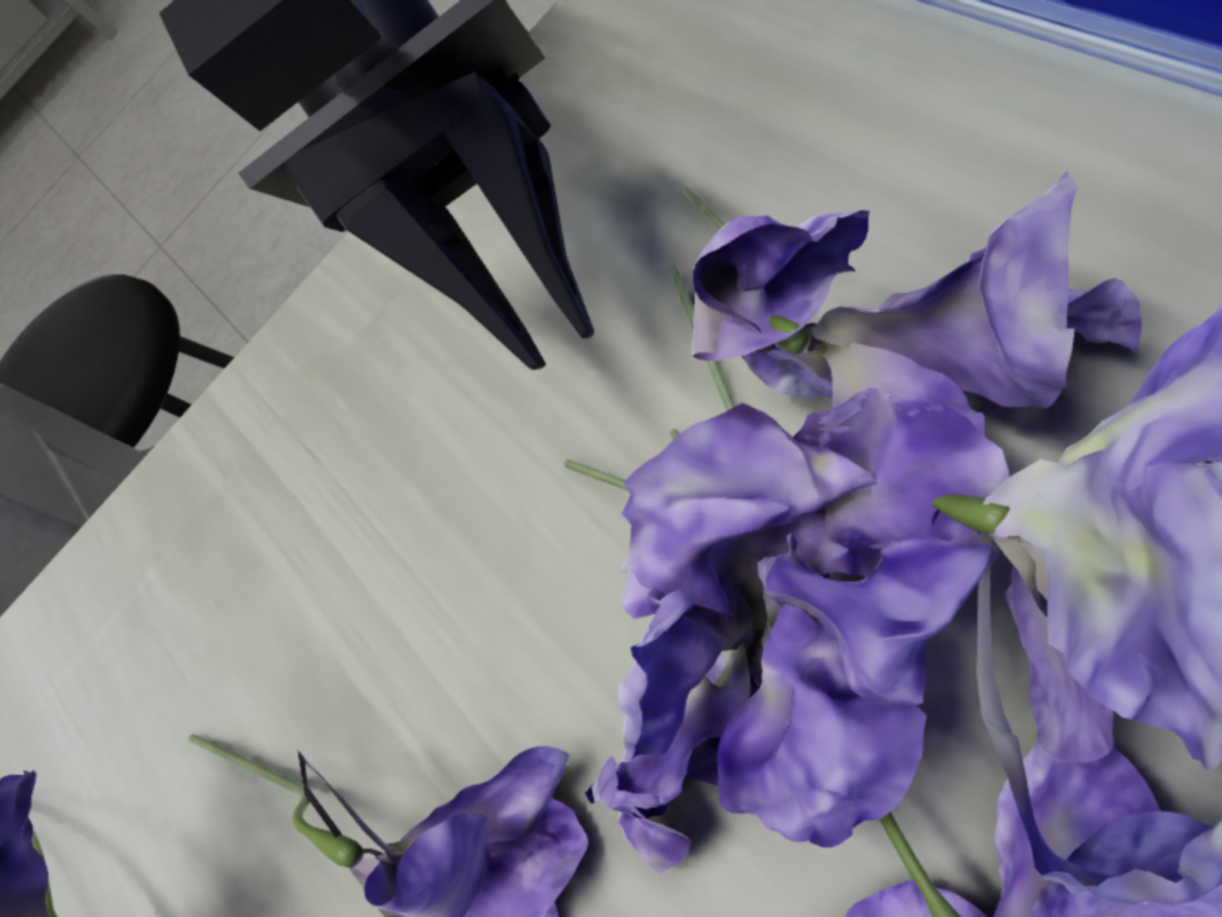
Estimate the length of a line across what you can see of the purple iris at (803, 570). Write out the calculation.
Actual size ≈ 11.8 cm
Edges: (761, 823), (830, 409)
Size in the image = sqrt((830 - 761)^2 + (823 - 409)^2) = 420 px
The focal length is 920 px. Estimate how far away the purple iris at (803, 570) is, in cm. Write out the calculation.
Distance from the camera = focal length * actual size / size in the image = 920 * 11.8 / 420 = 25.8 cm
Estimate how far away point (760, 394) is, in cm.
38.5
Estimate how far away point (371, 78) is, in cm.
29.1
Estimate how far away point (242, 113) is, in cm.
24.0
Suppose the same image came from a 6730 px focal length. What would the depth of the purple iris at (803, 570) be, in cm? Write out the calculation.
Distance from the camera = focal length * actual size / size in the image = 6730 * 11.8 / 420 = 189.1 cm
